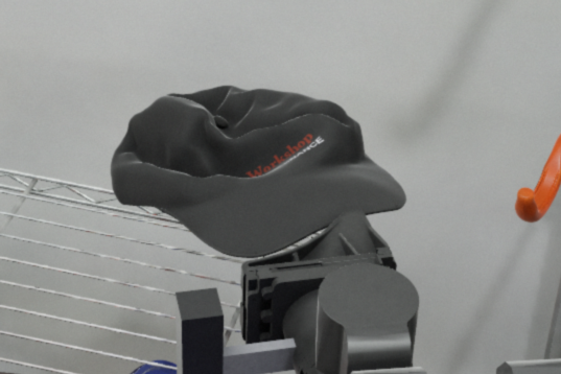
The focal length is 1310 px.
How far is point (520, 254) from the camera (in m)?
1.68
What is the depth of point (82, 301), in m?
1.74
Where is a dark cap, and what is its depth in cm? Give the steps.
Pixel: (278, 187)
Endpoints: (110, 171), (387, 171)
Size in pixels = 387 − 110 = 277 px
Actual size ≈ 21.7 cm
Distance = focal length × actual size / size in pixels = 1310 × 21.7 / 277 = 102.6 cm
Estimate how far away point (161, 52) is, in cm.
150.1
